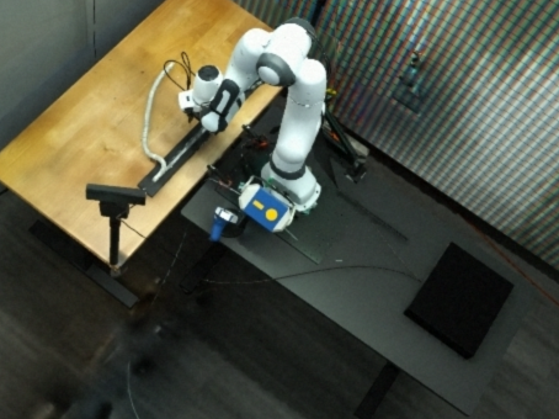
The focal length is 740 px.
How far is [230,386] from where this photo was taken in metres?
3.100

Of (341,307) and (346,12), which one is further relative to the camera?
(346,12)

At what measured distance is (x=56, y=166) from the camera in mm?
2573

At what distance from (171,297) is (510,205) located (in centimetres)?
157.0

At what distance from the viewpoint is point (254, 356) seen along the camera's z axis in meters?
3.175

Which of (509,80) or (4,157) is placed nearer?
(4,157)

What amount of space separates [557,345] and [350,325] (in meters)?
1.445

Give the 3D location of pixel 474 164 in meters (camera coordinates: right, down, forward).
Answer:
(0.861, -0.198, 3.305)

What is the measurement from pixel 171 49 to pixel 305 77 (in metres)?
0.960

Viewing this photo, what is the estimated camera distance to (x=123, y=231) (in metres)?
2.521

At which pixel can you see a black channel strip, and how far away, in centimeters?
[176,155], 267.5 centimeters

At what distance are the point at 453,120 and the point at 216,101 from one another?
129.8 cm

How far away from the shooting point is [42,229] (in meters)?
3.191

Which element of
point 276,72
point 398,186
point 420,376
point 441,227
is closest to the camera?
point 276,72

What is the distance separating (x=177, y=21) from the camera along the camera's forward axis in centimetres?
294.5

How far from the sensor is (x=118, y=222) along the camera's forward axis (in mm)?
2171

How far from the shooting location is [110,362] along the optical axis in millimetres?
3041

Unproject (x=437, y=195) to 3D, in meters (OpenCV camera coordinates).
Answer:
(0.786, -0.070, 3.710)

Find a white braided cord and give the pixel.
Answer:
(150, 99)
